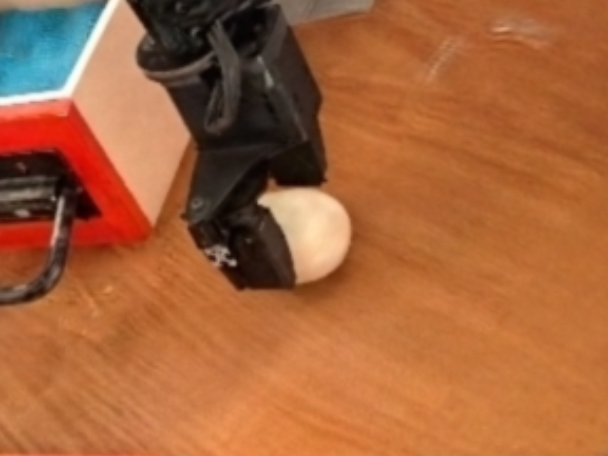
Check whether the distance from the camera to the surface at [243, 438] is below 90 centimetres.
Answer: yes
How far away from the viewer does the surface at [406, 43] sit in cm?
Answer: about 63.3 centimetres
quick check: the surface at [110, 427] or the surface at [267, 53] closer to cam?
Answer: the surface at [267, 53]
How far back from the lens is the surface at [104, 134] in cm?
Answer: about 57.4 centimetres
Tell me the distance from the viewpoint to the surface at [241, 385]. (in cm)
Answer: about 52.3 centimetres
